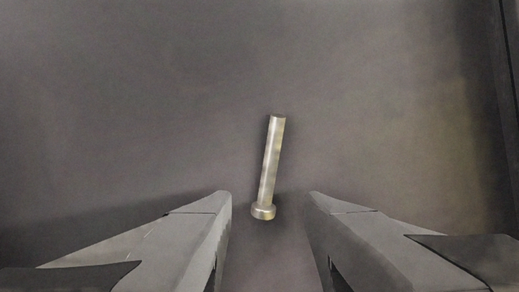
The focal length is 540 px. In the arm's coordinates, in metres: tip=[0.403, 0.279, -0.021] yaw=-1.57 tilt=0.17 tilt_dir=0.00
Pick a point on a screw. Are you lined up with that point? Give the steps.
Screw: at (267, 208)
Going straight down, the gripper lands at: (268, 186)
Offset right in the picture ≈ 0.000 m
Offset up in the picture ≈ -0.006 m
Picture right, in the arm's axes = (cos(yaw), sin(yaw)) = (cos(-1.57), sin(-1.57)) = (0.001, -1.000)
Picture up, in the arm's axes = (-sin(yaw), cos(yaw)) = (1.000, 0.001)
Move = offset right * picture right + offset up * picture up = 0.000 * (0.001, -1.000) + (-0.006) * (1.000, 0.001) = (-0.006, 0.000) m
Target = tip + move = (0.403, 0.279) + (-0.006, 0.000) = (0.397, 0.279) m
Distance to move = sqrt((-0.006)^2 + 0.000^2) = 0.006 m
Lined up (within 0.02 m)? 0.006 < 0.02, so yes
